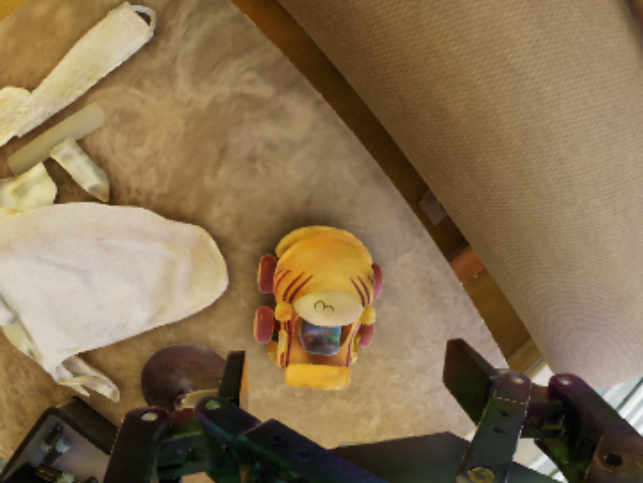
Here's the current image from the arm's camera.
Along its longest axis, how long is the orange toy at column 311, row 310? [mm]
Best guess, 120mm.
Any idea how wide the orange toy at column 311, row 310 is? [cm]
About 7.0cm.
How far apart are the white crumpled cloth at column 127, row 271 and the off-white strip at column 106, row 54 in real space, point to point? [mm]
Estimated: 177mm.
